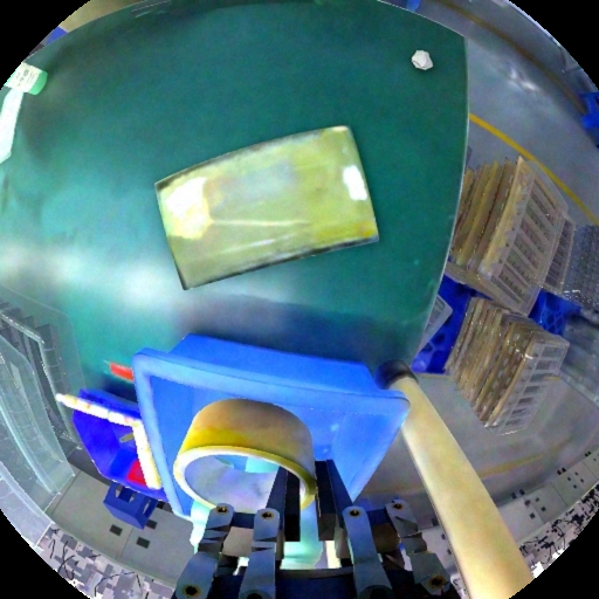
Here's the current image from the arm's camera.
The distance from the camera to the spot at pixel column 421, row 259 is 18.9 centimetres.
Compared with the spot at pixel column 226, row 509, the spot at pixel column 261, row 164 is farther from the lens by 8.5 centimetres.
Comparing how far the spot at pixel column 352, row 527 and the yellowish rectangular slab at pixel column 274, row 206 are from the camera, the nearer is the spot at pixel column 352, row 527.
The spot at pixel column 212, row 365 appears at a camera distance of 14.1 centimetres.
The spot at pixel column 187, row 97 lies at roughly 14.8 centimetres from the camera.
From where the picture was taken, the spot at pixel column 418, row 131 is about 15.8 centimetres away.
